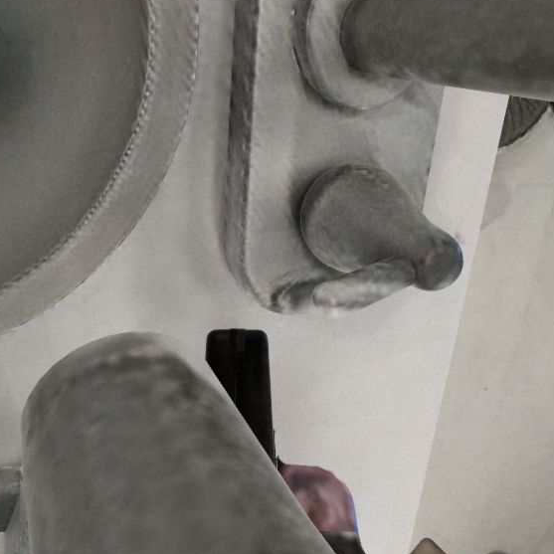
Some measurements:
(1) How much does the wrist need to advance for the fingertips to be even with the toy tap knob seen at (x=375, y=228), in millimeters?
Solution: ~22 millimeters.
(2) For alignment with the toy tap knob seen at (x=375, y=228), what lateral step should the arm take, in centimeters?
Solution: Right 3.0 centimeters.
